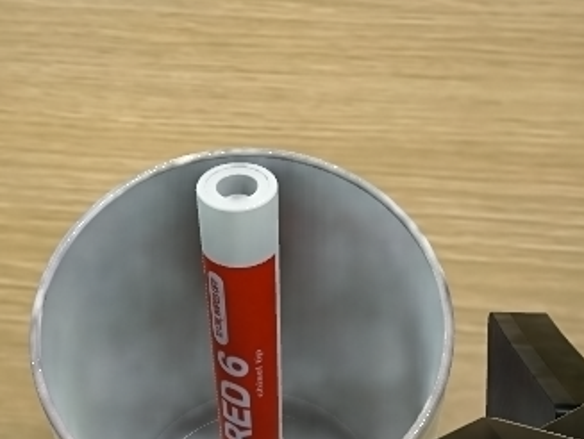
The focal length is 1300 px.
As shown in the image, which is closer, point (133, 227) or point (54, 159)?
point (133, 227)

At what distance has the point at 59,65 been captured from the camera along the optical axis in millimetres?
472

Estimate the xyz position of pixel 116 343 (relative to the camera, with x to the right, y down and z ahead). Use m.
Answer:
(-0.044, 0.031, 0.329)

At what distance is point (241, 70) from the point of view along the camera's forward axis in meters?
0.469

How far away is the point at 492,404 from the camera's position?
0.167 metres

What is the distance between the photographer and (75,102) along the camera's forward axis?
0.462 meters

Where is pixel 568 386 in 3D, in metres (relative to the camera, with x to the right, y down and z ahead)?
(0.029, 0.018, 0.139)

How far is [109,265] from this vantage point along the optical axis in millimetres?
305

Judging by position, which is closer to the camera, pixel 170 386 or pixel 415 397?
pixel 415 397

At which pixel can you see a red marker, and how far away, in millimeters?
[238, 332], 307 millimeters

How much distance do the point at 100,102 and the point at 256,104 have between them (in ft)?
0.182

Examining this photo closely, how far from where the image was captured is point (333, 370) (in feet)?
1.191

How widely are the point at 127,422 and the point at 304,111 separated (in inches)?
5.83

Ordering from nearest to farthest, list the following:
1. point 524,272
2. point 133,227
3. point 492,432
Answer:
point 492,432 < point 133,227 < point 524,272

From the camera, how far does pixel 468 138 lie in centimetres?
45.2

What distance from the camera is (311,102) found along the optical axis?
46.1 cm

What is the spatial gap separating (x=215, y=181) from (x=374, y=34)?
200 millimetres
